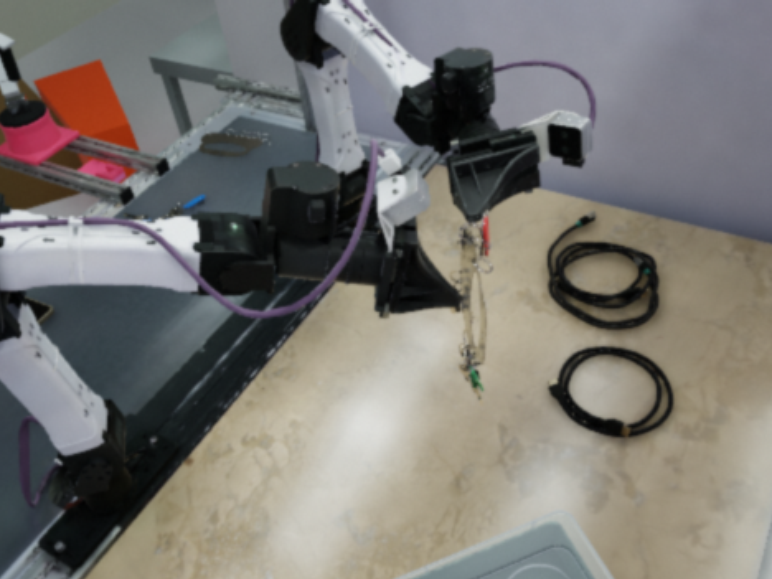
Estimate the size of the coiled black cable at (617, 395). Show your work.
Real span ≈ 15.7 cm
Opposite edges: (575, 353), (652, 430)
Span in the image = √((652 - 575)² + (430 - 353)²) = 109 px
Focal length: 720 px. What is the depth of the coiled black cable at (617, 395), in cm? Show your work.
Distance = focal length × real span / span in the image = 720 × 15.7 / 109 = 103.7 cm
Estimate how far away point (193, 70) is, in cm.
190.3
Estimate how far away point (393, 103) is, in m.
0.941
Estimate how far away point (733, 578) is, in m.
0.813
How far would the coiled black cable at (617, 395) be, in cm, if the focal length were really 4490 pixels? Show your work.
Distance = focal length × real span / span in the image = 4490 × 15.7 / 109 = 646.7 cm
